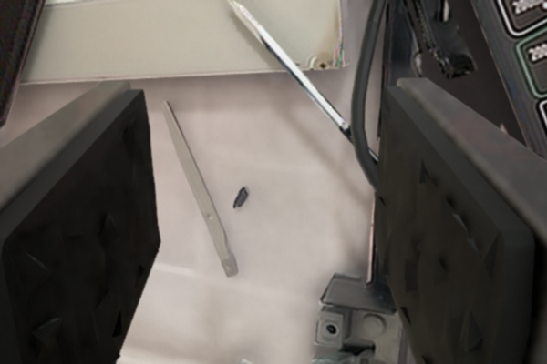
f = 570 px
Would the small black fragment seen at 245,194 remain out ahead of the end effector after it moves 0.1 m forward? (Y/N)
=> N.
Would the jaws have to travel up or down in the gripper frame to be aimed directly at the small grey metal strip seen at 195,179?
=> down
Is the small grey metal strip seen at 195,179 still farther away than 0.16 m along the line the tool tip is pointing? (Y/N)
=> N.
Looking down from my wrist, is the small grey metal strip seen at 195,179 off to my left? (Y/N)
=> Y.
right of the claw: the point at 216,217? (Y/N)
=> N.
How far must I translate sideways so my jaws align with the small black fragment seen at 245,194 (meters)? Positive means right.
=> -0.007
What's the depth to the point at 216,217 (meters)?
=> 0.178
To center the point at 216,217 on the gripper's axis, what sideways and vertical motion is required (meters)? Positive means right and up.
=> -0.017, -0.049
